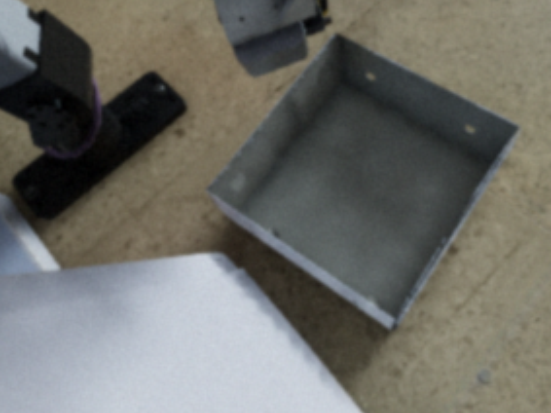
I'm checking: the open box @ (337, 187) further than 1 meter from the camera? Answer: Nope.
is the camera less than 0.82 meters away from the surface at (246, 283) Answer: Yep.
Work out which of the surface at (86, 180) and the surface at (135, 291) is closer to the camera. Answer: Pretty sure it's the surface at (135, 291).
